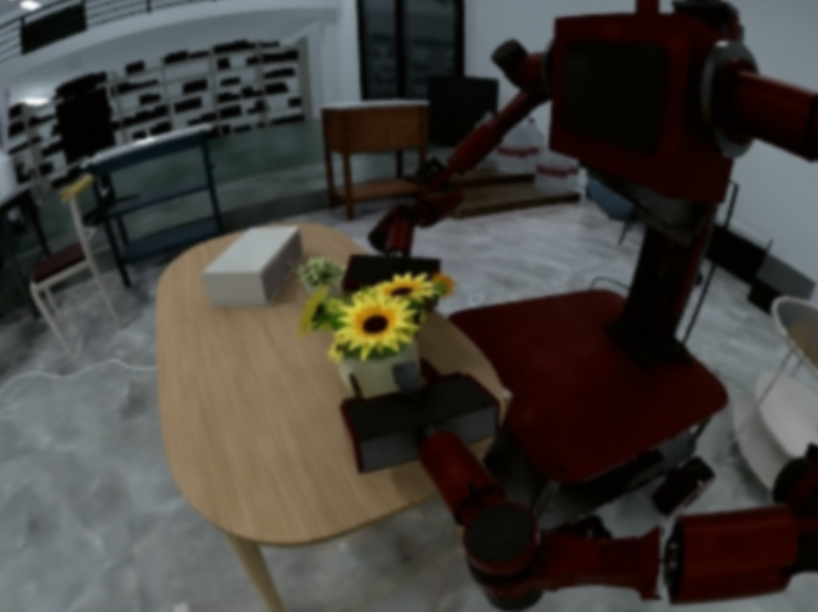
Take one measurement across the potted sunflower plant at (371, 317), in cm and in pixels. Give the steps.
Physical span ≈ 15.6 cm
Endpoints: (318, 287), (416, 343)
Apparent span = sqrt((416 - 318)^2 + (343 - 287)^2) = 113 px
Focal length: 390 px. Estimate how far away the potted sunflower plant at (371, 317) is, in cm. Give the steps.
Distance from the camera = focal length * physical span / apparent span = 390 * 15.6 / 113 = 53.8 cm
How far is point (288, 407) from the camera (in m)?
0.549
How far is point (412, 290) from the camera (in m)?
0.507
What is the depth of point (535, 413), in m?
0.694
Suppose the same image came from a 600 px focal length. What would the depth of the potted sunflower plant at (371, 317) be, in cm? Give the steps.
Distance from the camera = focal length * physical span / apparent span = 600 * 15.6 / 113 = 82.8 cm
